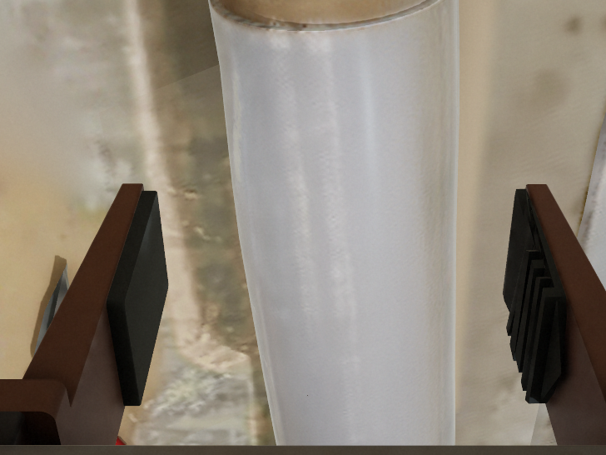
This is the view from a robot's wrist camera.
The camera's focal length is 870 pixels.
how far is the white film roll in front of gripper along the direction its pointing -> roughly 72 mm
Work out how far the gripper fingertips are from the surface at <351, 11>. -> roughly 77 mm
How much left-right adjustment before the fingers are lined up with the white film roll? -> 16 mm right
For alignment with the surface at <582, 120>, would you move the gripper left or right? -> right
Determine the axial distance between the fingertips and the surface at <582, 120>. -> roughly 145 mm
